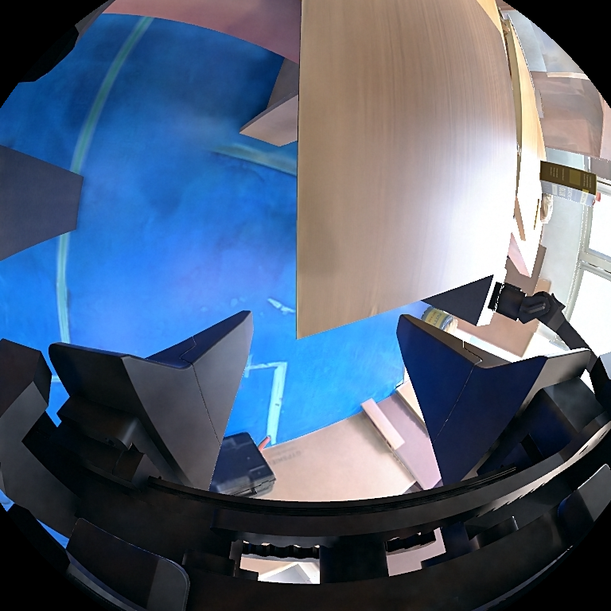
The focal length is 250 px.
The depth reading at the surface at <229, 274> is 75.1 centimetres.
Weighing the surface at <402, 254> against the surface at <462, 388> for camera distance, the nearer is the surface at <462, 388>.
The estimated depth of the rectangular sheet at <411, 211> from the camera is 14.1 centimetres.
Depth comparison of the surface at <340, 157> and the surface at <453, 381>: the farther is the surface at <340, 157>.
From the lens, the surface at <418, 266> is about 16.5 centimetres away.
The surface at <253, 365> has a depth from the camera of 92.6 centimetres.
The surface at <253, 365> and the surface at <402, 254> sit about 85.9 centimetres from each other.
